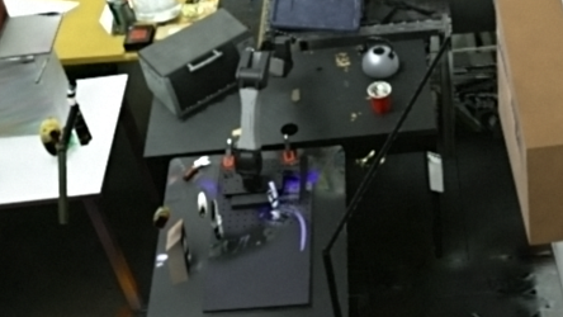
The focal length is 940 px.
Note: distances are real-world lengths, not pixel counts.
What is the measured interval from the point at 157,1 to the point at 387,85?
110.6cm

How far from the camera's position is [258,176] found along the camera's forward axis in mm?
3113

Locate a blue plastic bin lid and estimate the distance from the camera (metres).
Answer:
(326, 0), 3.690 metres

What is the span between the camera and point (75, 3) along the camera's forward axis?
13.380 feet

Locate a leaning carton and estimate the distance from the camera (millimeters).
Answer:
(533,33), 2832 millimeters

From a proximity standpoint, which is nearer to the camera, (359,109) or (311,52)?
(359,109)

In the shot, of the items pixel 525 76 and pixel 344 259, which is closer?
pixel 525 76

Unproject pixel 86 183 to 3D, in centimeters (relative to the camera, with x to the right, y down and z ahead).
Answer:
(-68.9, 8.7, 340.8)

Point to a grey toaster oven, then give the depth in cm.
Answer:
[203, 43], 347.5 cm

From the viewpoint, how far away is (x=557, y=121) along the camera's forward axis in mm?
2687

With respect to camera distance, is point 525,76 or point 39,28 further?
point 39,28

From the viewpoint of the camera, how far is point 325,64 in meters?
3.614

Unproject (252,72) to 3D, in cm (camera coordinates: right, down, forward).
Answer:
(-9.1, -27.3, 301.6)

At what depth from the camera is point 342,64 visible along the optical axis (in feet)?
11.806

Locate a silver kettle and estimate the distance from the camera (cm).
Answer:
(375, 66), 347.1 cm

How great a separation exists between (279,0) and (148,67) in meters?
0.605

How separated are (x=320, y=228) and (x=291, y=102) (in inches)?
24.56

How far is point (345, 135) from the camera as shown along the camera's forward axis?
3334 mm

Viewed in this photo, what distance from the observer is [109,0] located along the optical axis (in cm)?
392.7

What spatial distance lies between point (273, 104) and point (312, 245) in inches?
27.16

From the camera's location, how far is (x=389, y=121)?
3348 mm
